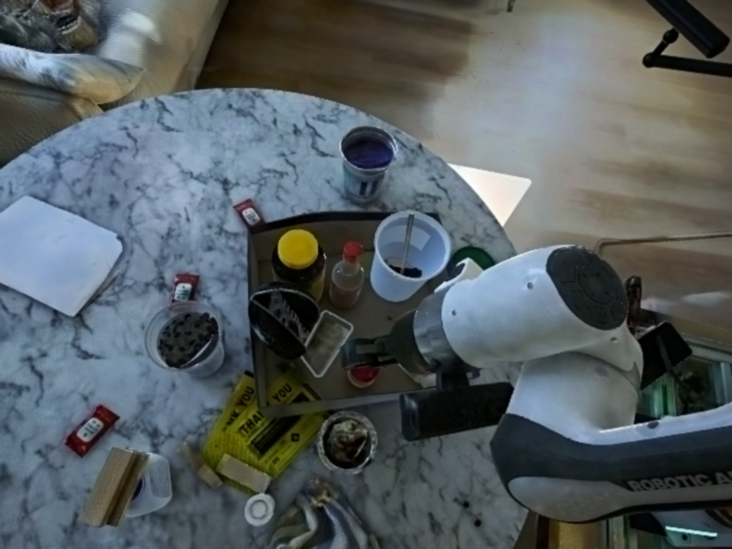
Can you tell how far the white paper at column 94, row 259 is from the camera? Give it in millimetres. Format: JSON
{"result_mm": 741}
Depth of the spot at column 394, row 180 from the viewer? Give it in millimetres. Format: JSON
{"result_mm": 886}
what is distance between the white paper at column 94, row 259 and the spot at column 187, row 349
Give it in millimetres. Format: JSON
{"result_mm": 269}
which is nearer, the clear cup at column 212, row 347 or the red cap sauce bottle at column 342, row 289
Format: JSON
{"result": "clear cup"}
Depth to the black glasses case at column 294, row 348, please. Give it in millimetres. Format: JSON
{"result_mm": 613}
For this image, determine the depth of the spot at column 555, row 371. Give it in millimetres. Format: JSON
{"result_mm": 370}
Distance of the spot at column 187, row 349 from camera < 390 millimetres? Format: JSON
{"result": false}
